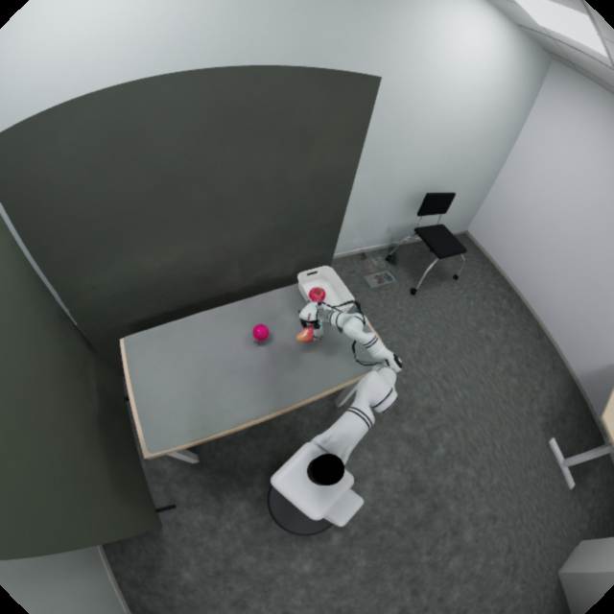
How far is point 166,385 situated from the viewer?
43.77 inches

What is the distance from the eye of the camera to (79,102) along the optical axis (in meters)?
0.519

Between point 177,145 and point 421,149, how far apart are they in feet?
6.720

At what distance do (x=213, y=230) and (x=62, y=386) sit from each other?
1.033m

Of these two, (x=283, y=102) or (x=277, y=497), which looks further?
(x=277, y=497)

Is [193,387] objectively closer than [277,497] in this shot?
Yes

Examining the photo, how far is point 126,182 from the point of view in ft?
2.760

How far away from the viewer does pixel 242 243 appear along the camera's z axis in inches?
54.38

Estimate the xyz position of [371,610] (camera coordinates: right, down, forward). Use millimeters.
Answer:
(426, 1997, 1071)

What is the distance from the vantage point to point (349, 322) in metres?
0.988

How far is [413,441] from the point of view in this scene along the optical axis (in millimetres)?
1848

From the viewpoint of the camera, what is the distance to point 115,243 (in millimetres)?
1009

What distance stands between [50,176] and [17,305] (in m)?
0.522

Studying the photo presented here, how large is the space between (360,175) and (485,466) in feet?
8.469

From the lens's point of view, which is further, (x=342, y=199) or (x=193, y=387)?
(x=342, y=199)

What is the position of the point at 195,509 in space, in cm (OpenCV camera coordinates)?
(-70.8, 128.6, 139.3)

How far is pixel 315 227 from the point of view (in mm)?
1530
